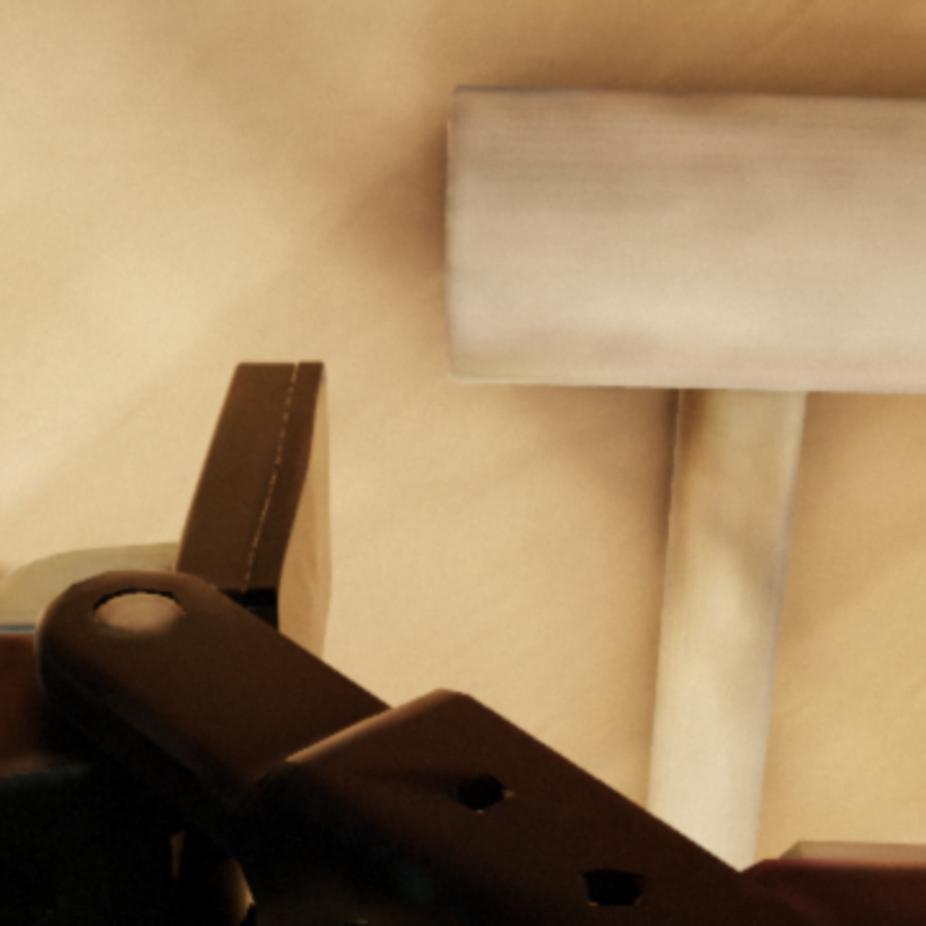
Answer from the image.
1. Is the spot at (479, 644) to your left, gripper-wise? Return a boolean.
true
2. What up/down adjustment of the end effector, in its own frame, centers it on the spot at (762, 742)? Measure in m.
down: 0.06 m
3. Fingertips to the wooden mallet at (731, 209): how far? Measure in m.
0.03 m
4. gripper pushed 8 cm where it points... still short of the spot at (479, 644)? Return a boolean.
false
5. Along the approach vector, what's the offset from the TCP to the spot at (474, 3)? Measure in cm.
5 cm
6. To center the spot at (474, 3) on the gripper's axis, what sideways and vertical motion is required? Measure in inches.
left: 1 in and up: 1 in
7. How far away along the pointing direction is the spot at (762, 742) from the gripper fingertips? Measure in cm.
4 cm
